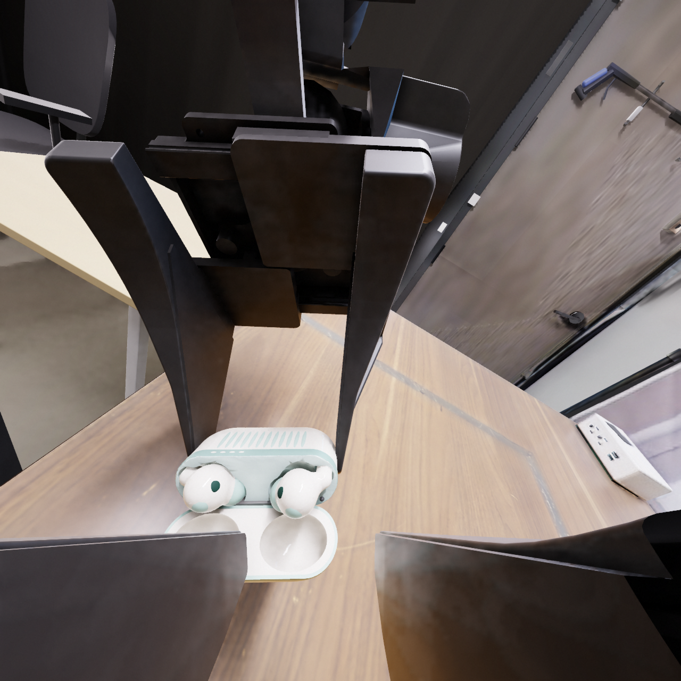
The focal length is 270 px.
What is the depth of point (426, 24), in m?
1.142
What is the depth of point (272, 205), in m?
0.095
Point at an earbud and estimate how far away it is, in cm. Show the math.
Location: (305, 491)
Opposite edges: (284, 475), (317, 499)
Apparent span = sqrt((317 - 284)**2 + (499 - 475)**2) = 41 px
True span ~ 1.4 cm
Depth = focal length * true span / apparent span = 270 * 1.4 / 41 = 9.2 cm
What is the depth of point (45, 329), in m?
1.093
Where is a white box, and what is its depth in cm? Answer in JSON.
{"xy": [633, 467], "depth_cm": 45.3}
